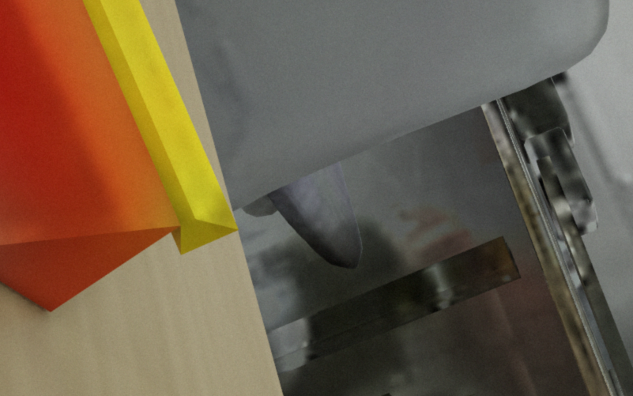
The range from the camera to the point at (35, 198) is 20 centimeters.
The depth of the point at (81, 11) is 21 centimeters.
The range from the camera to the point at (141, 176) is 21 centimeters.
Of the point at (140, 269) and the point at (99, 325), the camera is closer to the point at (99, 325).
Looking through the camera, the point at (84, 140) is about 21 centimeters away.
